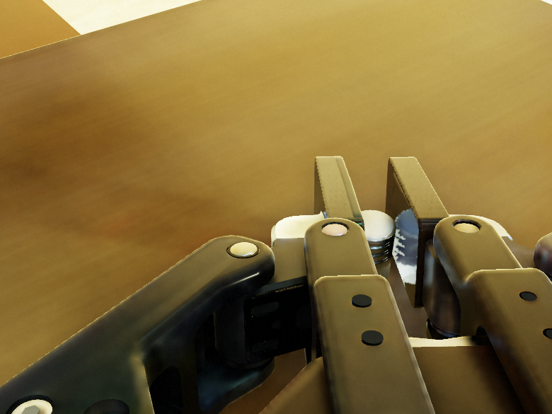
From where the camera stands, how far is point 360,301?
9.9 centimetres

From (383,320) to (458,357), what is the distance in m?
0.01

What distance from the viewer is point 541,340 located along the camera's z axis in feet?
0.30

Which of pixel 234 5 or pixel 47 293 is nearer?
pixel 47 293

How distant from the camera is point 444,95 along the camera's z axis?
9.27 inches

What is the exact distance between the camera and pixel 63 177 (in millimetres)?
200

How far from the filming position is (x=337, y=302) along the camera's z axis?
3.92 inches

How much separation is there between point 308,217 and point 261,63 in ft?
0.40

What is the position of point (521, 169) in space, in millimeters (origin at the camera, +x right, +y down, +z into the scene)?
(74, -11, 203)

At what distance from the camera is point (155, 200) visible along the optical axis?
0.19 m

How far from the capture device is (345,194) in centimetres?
14.8

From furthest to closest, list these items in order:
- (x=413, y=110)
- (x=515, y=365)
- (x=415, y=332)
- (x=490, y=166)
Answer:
1. (x=413, y=110)
2. (x=490, y=166)
3. (x=415, y=332)
4. (x=515, y=365)

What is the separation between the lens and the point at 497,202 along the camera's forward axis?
191 millimetres

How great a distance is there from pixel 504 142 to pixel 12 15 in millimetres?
784

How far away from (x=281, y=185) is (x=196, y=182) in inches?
0.98

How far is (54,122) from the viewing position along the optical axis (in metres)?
0.22

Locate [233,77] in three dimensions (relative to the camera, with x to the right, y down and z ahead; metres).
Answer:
(-0.015, -0.047, 0.245)

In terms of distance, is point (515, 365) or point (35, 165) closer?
point (515, 365)

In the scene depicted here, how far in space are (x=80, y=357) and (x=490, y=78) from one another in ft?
0.64

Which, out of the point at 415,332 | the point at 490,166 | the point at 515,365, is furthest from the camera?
the point at 490,166

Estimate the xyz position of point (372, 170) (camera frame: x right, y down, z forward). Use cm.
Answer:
(2.9, -1.1, 20.3)

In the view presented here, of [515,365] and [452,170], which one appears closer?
[515,365]

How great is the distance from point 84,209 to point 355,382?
0.12m
